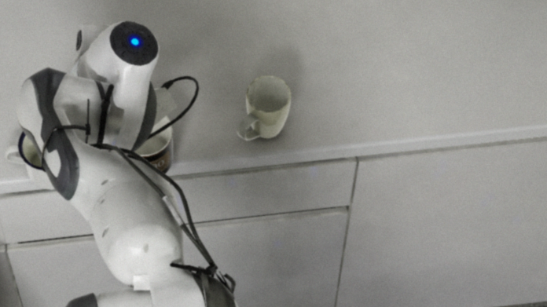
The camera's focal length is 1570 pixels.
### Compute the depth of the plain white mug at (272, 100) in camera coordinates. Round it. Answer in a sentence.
The z-distance from the camera to the plain white mug at (272, 100) is 2.5 m.

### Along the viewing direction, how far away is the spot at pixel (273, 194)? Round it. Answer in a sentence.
From the lens, the spot at pixel (273, 194) is about 2.7 m away.

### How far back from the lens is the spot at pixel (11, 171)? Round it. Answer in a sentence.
The spot at pixel (11, 171) sits 2.5 m from the camera.

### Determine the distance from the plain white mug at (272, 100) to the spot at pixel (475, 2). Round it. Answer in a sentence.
The real-world distance between the plain white mug at (272, 100) and the spot at pixel (475, 2) is approximately 0.4 m.

